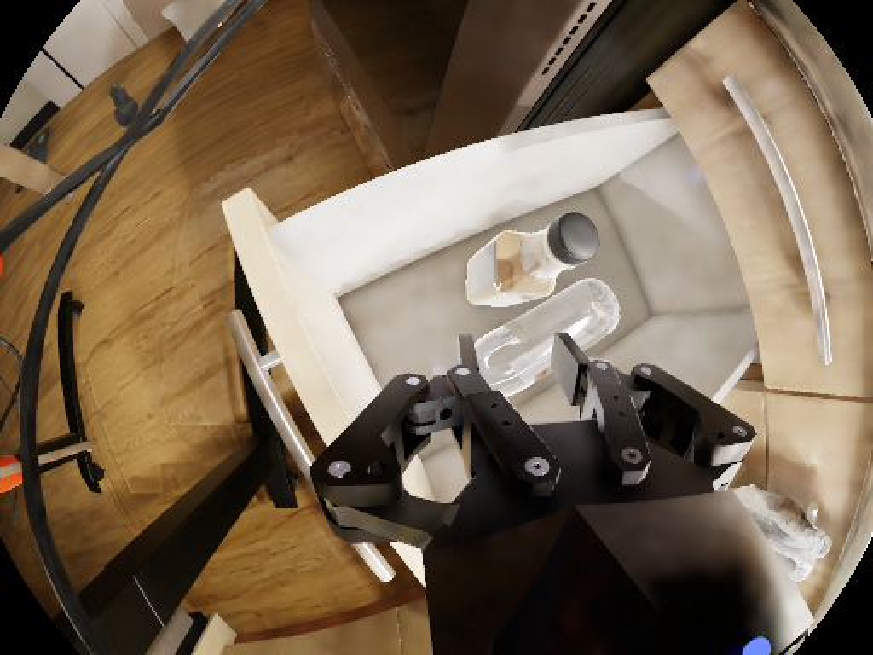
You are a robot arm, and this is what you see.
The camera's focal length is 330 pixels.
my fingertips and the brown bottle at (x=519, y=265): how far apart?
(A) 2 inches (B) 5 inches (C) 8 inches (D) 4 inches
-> (B)
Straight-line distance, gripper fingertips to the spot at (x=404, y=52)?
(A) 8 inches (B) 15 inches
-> (B)
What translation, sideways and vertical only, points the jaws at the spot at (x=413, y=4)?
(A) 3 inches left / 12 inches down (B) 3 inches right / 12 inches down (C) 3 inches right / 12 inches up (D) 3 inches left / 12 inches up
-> (D)
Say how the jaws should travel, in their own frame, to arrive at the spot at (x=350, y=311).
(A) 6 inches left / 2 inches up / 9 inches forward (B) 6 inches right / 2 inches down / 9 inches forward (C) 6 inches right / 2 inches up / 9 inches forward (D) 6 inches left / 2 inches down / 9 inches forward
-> (D)
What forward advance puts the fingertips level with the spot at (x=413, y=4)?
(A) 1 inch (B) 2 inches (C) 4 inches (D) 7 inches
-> (D)
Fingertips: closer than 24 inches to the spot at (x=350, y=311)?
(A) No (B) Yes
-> (B)
